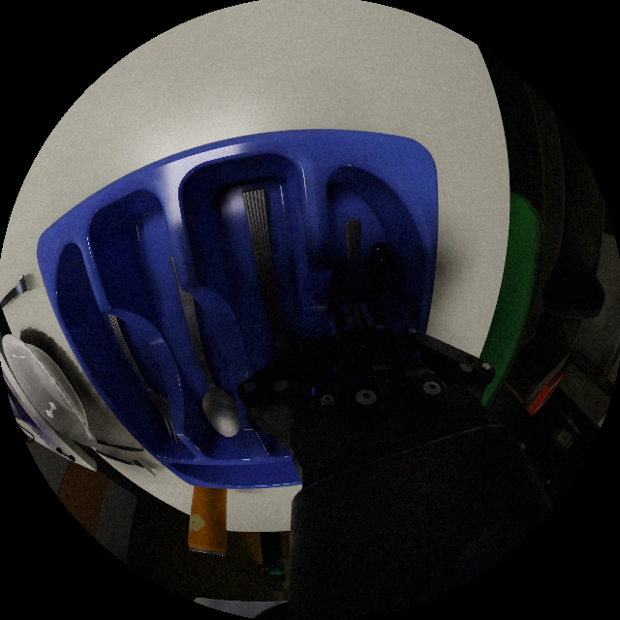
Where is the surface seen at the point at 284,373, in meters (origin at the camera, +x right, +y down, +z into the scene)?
(-0.011, 0.027, 0.090)

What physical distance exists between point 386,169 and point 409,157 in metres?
0.017

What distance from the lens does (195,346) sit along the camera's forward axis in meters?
0.152

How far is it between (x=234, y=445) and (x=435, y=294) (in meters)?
0.251

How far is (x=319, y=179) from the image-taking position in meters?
0.086

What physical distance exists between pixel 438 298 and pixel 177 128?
256 millimetres

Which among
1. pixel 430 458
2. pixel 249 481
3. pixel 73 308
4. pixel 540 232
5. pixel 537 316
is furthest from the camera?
pixel 537 316

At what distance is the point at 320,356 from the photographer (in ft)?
0.375

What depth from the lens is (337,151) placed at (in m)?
0.081

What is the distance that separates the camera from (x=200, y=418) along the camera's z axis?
0.178 meters

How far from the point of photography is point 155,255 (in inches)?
4.92

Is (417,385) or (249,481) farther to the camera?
(249,481)

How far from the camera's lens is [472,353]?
0.746 ft

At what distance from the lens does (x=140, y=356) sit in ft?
0.512

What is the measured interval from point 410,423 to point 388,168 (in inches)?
4.42

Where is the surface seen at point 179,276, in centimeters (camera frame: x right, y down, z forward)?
(-6.6, -1.7, 9.5)

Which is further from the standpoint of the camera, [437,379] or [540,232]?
[540,232]

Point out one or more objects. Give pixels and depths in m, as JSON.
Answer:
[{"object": "orange drink can", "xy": [206, 529], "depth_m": 0.163}, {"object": "ribbed knife", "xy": [259, 226], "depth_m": 0.126}, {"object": "spoon", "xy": [215, 410], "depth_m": 0.190}, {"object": "ribbed fork", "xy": [159, 401], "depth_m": 0.178}]
